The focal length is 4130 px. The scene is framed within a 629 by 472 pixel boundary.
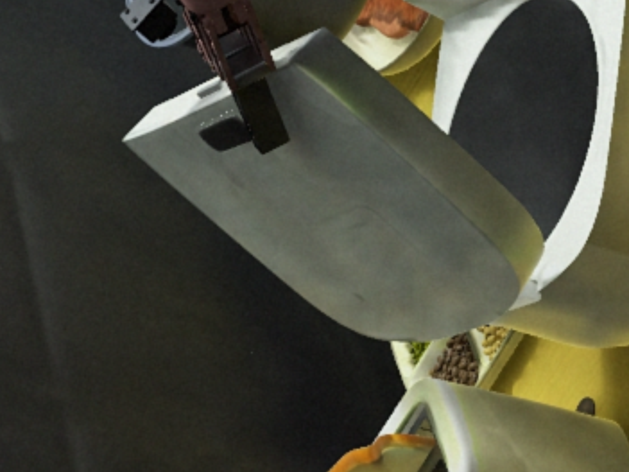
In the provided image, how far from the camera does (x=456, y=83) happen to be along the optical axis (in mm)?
2882

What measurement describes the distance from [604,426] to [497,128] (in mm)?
224

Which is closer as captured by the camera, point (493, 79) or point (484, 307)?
point (484, 307)

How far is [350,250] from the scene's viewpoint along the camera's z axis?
271.4 cm

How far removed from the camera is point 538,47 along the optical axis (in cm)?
287.2

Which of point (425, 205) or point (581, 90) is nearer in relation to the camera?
point (425, 205)

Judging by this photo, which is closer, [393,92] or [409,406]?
[393,92]

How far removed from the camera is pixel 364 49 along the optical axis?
3.324 m

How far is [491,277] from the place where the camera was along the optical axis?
265.6 centimetres

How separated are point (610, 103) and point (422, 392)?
0.250 m

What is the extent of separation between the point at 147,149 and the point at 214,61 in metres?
0.206

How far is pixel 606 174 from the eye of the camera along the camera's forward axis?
2676mm

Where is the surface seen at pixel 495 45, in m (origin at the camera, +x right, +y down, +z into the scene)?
(0.125, -0.131, 2.863)

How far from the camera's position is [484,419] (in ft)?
9.101

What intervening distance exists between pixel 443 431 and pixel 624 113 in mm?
249

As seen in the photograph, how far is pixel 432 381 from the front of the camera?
279.3cm

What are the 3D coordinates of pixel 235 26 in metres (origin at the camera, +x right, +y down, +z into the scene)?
(-0.049, -0.129, 2.544)
